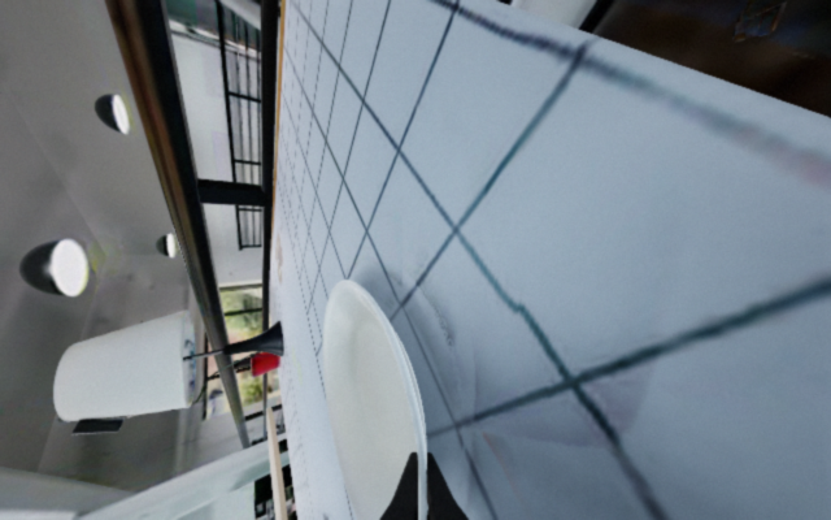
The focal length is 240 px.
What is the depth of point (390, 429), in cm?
15.6
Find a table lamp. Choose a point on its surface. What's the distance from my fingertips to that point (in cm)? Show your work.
Where the fingertips would meet: at (421, 464), depth ≈ 11.1 cm
Table lamp: at (140, 360), depth ≈ 47.9 cm
Ahead = object depth - fingertip depth = 47.9 - 11.1 = 36.8 cm
Right of the fingertips ≈ -54.2 cm
Down from the fingertips ≈ 10.4 cm
Total distance = sqrt(ahead^2 + right^2 + down^2) = sqrt(36.8^2 + (-54.2)^2 + 10.4^2) = 66.3 cm
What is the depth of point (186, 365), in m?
0.651
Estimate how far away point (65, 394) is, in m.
0.434
